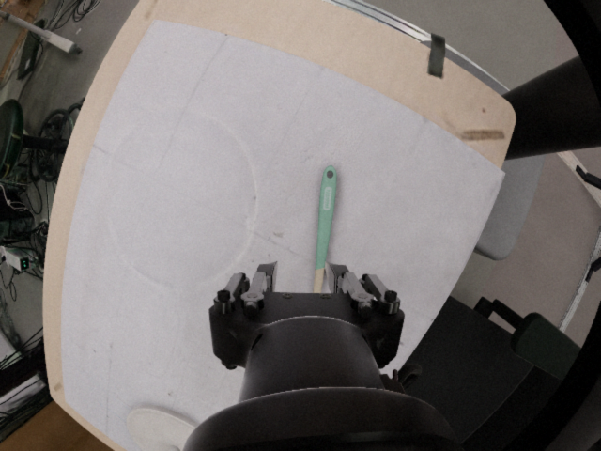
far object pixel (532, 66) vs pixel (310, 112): Pixel (532, 66).
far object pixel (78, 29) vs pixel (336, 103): Pixel (78, 29).
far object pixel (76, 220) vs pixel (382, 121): Pixel (76, 220).
